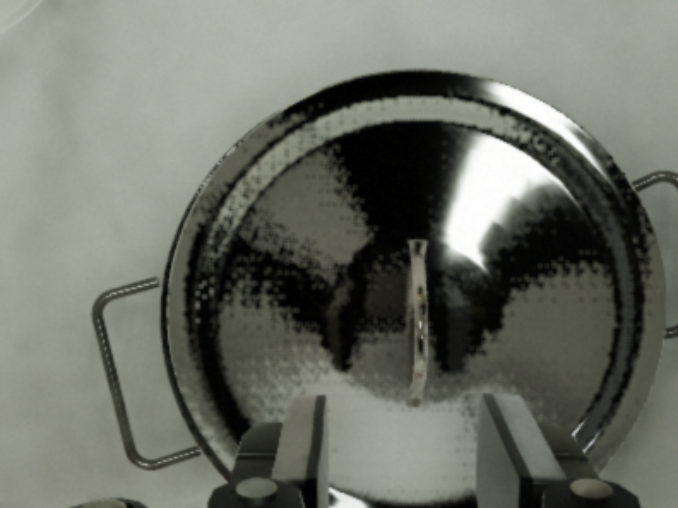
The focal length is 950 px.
true distance the spot at <36, 317> to the steel pot at <178, 455>: 6 centimetres.
Euclidean the spot at <77, 348>–the spot at <665, 466>: 15 centimetres.
range to the steel pot at <178, 455>: 20 centimetres.
true distance the spot at <57, 315> to the spot at <55, 245>: 2 centimetres.
distance from camera to the spot at <57, 315>: 23 centimetres.
camera depth of the spot at <665, 466>: 24 centimetres.
